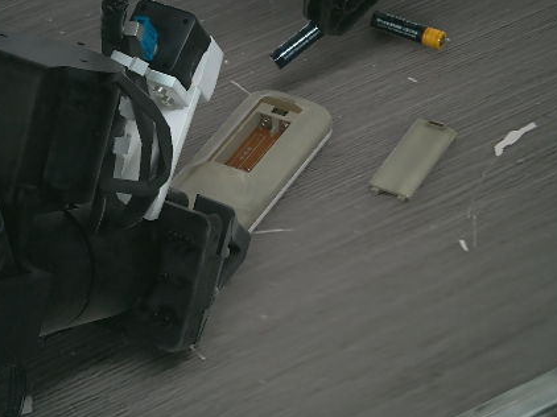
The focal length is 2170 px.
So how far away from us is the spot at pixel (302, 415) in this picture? 39.0 inches, roughly.
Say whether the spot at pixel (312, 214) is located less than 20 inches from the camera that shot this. No.
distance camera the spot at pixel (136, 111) It's roughly 36.9 inches from the lens.
